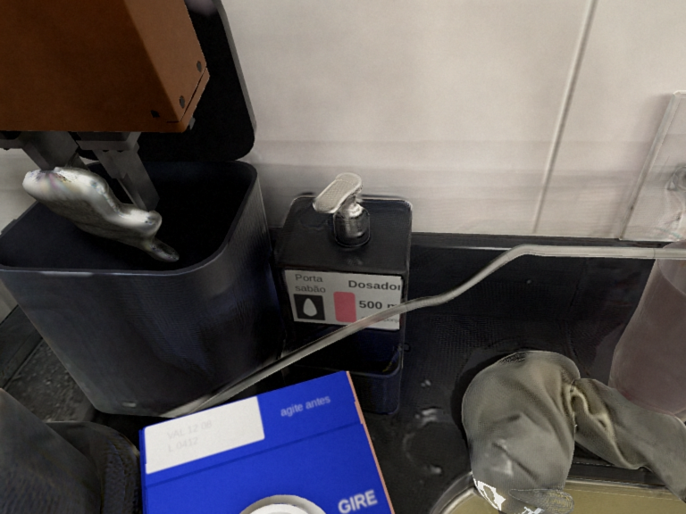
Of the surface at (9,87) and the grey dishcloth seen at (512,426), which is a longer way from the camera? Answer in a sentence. Of the surface at (9,87) and the grey dishcloth seen at (512,426), the more remote from the camera is the grey dishcloth seen at (512,426).
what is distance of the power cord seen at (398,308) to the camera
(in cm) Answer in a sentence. From where the picture was taken, the power cord seen at (398,308) is about 29.1 centimeters away.
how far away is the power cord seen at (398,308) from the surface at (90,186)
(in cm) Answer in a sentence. distance from the surface at (90,186) to the power cord seen at (398,308) is roughly 19.1 centimeters
